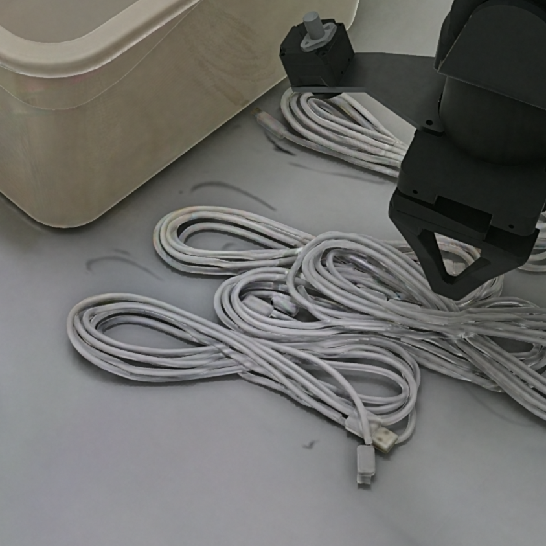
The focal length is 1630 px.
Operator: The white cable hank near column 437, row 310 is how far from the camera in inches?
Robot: about 34.6 inches
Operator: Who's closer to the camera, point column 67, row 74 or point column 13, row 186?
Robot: point column 67, row 74
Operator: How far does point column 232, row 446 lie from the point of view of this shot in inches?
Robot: about 33.3 inches
